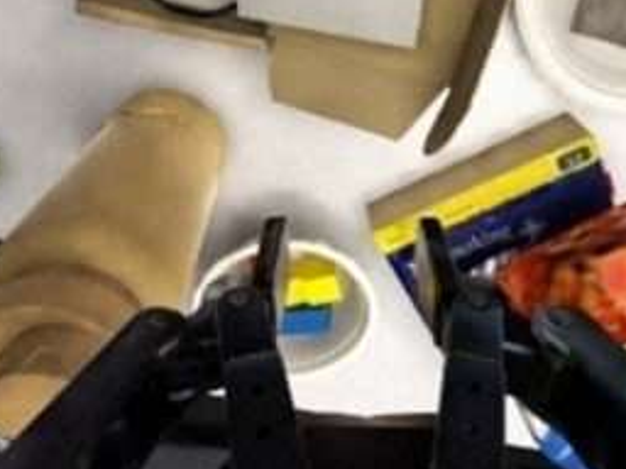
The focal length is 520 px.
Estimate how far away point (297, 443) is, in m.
0.086
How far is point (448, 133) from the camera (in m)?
0.302
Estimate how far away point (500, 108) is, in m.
0.425
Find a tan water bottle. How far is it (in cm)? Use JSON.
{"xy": [135, 243], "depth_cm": 23.4}
